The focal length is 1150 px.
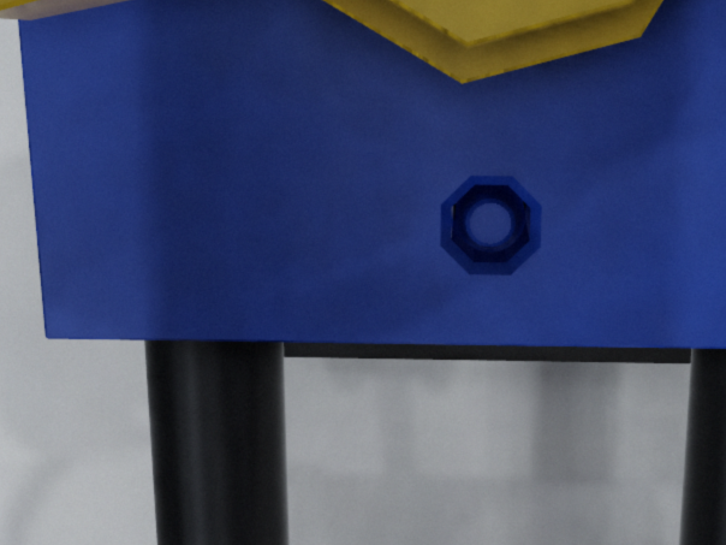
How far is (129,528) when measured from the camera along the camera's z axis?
22.4 cm

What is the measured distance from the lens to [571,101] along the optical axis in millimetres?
106

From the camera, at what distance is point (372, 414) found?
0.703 ft

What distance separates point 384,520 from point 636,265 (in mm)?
122

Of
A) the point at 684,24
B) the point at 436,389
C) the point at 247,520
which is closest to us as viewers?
the point at 684,24

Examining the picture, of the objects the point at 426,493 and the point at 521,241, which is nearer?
the point at 521,241

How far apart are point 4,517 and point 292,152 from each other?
144mm

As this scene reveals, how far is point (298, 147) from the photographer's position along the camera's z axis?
0.360 feet

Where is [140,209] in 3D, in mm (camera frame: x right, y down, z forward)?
(-21, -6, 113)

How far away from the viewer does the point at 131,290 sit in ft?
0.376

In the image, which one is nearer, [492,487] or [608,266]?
[608,266]

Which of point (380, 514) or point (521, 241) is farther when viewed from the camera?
point (380, 514)

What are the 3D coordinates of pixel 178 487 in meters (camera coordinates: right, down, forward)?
(-0.020, 0.023, 0.126)

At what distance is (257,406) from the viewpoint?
0.408ft

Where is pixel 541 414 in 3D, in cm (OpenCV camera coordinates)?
(3.3, 2.6, 21.1)

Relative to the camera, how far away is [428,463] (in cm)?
21.5

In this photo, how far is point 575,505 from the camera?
0.704 feet

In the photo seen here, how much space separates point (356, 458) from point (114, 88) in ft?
0.395

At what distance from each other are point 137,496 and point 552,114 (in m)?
0.143

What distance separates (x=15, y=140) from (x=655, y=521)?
13.6 centimetres

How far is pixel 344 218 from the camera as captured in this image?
0.364 ft

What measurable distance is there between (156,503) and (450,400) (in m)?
0.091

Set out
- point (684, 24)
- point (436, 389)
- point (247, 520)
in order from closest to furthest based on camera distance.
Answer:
point (684, 24), point (247, 520), point (436, 389)
